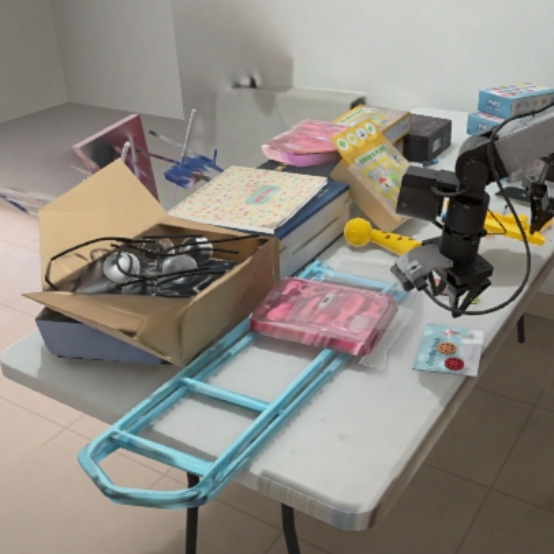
* **depth to point (435, 197) (m):** 1.02
* **depth to point (243, 295) (m):** 1.24
* **depth to the product box at (385, 165) (m):** 1.60
* **depth to the sketch book at (277, 199) (m):** 1.46
* **depth to the light blue packet at (441, 333) (m):** 1.21
* **depth to point (258, 201) (m):** 1.46
